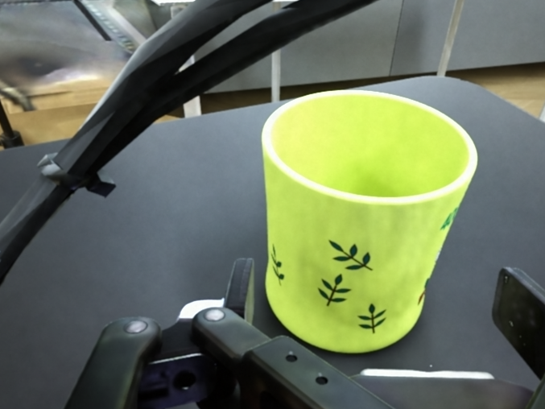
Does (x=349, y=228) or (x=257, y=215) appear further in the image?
(x=257, y=215)

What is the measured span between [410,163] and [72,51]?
46.18 inches

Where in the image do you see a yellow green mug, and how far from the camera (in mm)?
(357, 152), 234 mm

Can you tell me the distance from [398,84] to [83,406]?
1.412 ft

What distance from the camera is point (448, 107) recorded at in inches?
16.35

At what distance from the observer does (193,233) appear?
0.912 ft

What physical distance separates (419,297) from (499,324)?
0.054 metres

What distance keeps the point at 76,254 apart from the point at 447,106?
33.6cm

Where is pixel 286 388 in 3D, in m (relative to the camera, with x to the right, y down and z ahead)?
(0.003, 0.035, 0.086)

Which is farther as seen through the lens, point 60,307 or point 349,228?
point 60,307

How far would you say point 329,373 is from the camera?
3.49 inches

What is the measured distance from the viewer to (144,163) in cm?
33.6

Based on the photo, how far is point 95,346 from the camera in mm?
104

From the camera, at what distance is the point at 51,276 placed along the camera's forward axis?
25.1cm

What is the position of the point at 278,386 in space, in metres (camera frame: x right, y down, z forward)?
(0.001, 0.036, 0.088)

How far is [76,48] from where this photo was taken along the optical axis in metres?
1.198

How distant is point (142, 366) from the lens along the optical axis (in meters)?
0.101

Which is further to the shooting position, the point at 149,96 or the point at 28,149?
the point at 28,149
